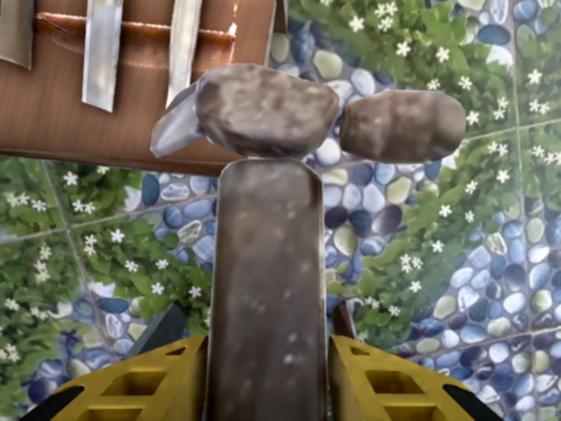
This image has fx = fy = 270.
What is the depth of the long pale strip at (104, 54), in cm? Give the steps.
Physical size ≈ 2.4 cm
Endpoints: (85, 53), (118, 56)
Size in the image = sqrt((118 - 85)^2 + (56 - 53)^2) = 33 px
Distance from the camera = focal length * physical size / size in the image = 270 * 2.4 / 33 = 19.6 cm
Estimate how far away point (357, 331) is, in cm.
52.9
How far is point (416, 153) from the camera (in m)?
0.090
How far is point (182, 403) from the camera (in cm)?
6.1
